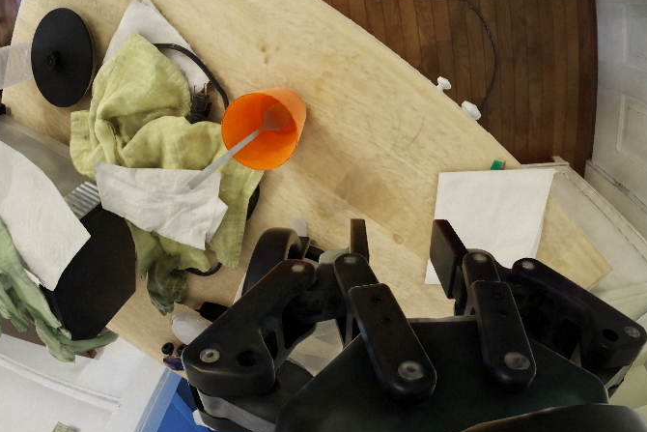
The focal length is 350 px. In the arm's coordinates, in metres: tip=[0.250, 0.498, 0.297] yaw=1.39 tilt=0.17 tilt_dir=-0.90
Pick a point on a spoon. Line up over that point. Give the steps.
Spoon: pixel (278, 111)
Where the gripper would land: (390, 116)
Gap right in the picture ≈ -0.121 m
Gap up in the picture ≈ 0.003 m
Picture right, in the arm's axes = (cos(yaw), sin(yaw)) = (cos(1.39), sin(1.39)) = (0.180, 0.984)
Picture up, in the arm's axes = (-sin(yaw), cos(yaw)) = (-0.984, 0.180)
Move = gap right · picture right + gap up · picture up = -0.121 · (0.180, 0.984) + 0.003 · (-0.984, 0.180) = (-0.025, -0.119) m
New position = tip + move = (0.250, 0.498) + (-0.025, -0.119) = (0.225, 0.379) m
Distance to move = √((-0.025)² + (-0.119)²) = 0.122 m
Lined up before moving (within 0.02 m)? 0.122 ≥ 0.02, so no
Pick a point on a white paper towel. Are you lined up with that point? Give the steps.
White paper towel: pixel (42, 233)
Where the gripper would land: (390, 116)
Gap right in the picture ≈ -0.338 m
Gap up in the picture ≈ -0.070 m
Picture right, in the arm's axes = (cos(yaw), sin(yaw)) = (cos(1.39), sin(1.39)) = (0.180, 0.984)
Picture up, in the arm's axes = (-sin(yaw), cos(yaw)) = (-0.984, 0.180)
Move = gap right · picture right + gap up · picture up = -0.338 · (0.180, 0.984) + (-0.070) · (-0.984, 0.180) = (0.008, -0.345) m
New position = tip + move = (0.250, 0.498) + (0.008, -0.345) = (0.258, 0.153) m
Distance to move = √(0.008² + (-0.345)²) = 0.345 m
Lined up (within 0.02 m)? 0.345 ≥ 0.02, so no
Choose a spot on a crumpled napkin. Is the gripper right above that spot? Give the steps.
Crumpled napkin: pixel (150, 188)
Where the gripper would land: (390, 116)
Gap right in the picture ≈ -0.258 m
Gap up in the picture ≈ -0.068 m
Picture right, in the arm's axes = (cos(yaw), sin(yaw)) = (cos(1.39), sin(1.39)) = (0.180, 0.984)
Picture up, in the arm's axes = (-sin(yaw), cos(yaw)) = (-0.984, 0.180)
Move = gap right · picture right + gap up · picture up = -0.258 · (0.180, 0.984) + (-0.068) · (-0.984, 0.180) = (0.020, -0.266) m
New position = tip + move = (0.250, 0.498) + (0.020, -0.266) = (0.270, 0.232) m
Distance to move = √(0.020² + (-0.266)²) = 0.267 m
Lined up (within 0.02 m)? 0.267 ≥ 0.02, so no
